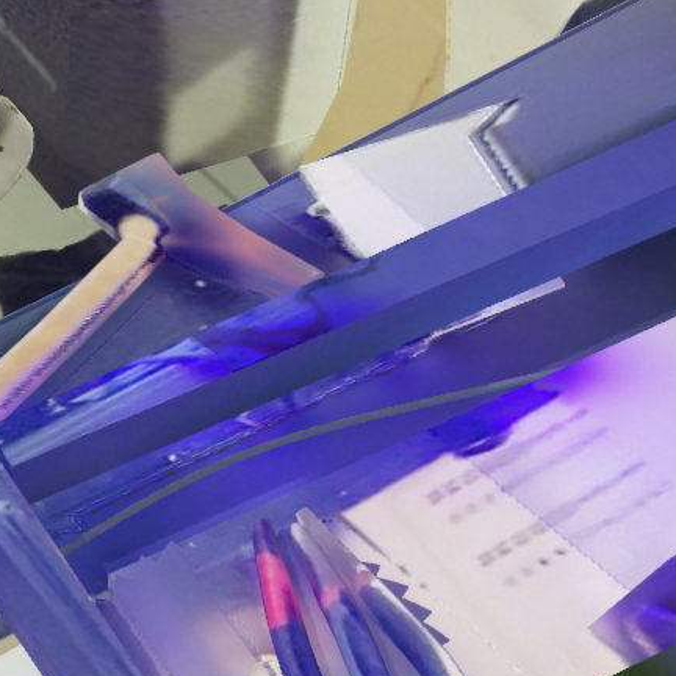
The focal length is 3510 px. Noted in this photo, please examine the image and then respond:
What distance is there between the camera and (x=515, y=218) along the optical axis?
171.4 centimetres

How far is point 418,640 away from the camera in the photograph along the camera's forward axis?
5.245 ft

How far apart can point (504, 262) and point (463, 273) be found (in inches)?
0.95

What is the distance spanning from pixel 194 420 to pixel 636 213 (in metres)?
0.253

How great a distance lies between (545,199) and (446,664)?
25.9 cm

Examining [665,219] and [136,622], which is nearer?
[136,622]

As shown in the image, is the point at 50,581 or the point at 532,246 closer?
the point at 50,581

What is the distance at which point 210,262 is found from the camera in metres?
1.755

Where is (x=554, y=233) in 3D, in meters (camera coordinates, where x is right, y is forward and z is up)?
(0.106, 1.710, 0.051)

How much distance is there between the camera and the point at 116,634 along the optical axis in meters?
1.593

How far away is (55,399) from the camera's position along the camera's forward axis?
5.307 feet

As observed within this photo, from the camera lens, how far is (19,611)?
1543mm

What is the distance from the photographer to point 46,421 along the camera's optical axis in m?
1.609

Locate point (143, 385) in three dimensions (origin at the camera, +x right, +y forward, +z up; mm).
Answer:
(-90, 1628, -22)

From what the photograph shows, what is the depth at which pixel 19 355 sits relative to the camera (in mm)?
1712

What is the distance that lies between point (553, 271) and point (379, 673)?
25.6cm
